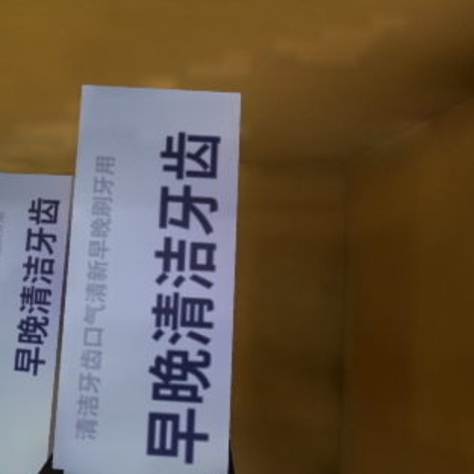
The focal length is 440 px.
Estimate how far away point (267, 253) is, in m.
0.356
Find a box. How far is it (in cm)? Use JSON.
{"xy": [124, 403], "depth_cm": 12.6}
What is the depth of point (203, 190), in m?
0.133
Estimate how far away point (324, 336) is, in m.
0.343
